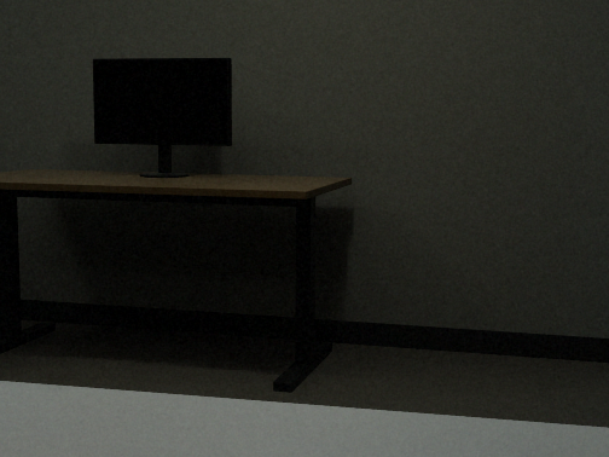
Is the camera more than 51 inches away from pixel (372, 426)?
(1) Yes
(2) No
2
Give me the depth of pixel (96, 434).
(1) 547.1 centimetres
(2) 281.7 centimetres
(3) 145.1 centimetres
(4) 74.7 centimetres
4
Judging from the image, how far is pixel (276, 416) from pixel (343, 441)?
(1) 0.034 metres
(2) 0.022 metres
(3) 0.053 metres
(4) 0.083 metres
4
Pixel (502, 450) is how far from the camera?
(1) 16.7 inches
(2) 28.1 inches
2
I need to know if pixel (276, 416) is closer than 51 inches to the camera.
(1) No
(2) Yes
2
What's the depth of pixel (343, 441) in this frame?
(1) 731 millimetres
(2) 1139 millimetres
1
